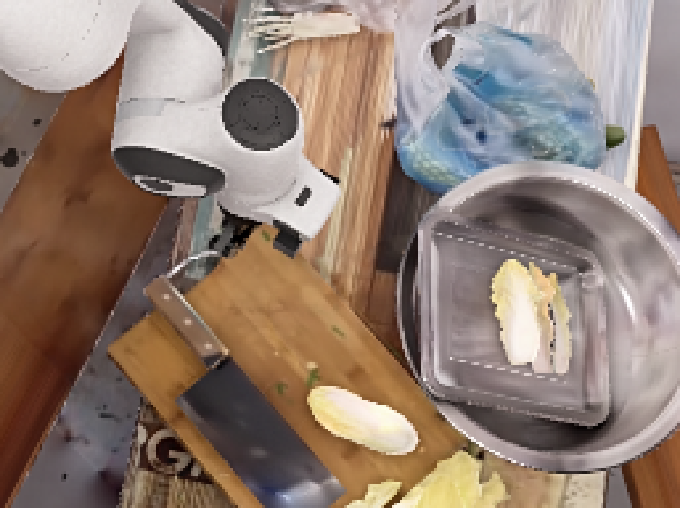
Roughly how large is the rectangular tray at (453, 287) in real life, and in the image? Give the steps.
Real size ≈ 21.3 cm
Opposite edges: (514, 230), (514, 409)
Apparent size = 409 - 230 = 179 px
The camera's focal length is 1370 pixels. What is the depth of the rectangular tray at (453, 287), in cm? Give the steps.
Depth = focal length · real size / apparent size = 1370 · 21.3 / 179 = 163.0 cm
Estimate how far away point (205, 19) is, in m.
1.282
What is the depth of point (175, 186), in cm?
127.9
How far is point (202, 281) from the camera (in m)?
1.607
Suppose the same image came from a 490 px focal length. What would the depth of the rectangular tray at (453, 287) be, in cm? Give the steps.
Depth = focal length · real size / apparent size = 490 · 21.3 / 179 = 58.3 cm
